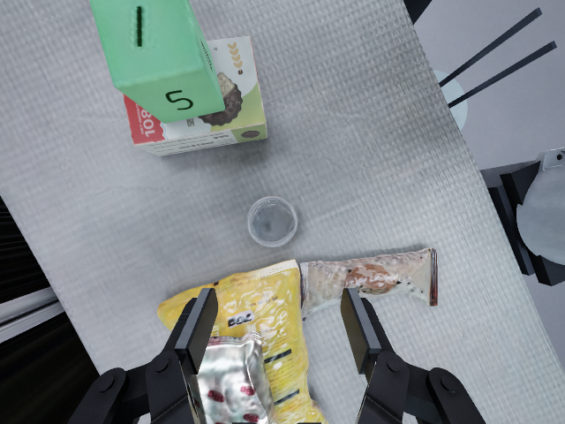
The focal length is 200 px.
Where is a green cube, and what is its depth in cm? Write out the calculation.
Pixel: (164, 85)
Edge pixels: (108, 69), (205, 41)
Apparent span = √((205 - 108)² + (69 - 41)²) = 101 px
Physical span ≈ 8.3 cm
Depth = focal length · physical span / apparent span = 200 · 8.3 / 101 = 16.4 cm
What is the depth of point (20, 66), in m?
0.262
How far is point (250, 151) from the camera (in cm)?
27.4
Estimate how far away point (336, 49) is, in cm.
27.4
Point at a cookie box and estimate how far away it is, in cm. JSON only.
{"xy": [238, 90], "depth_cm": 22.2}
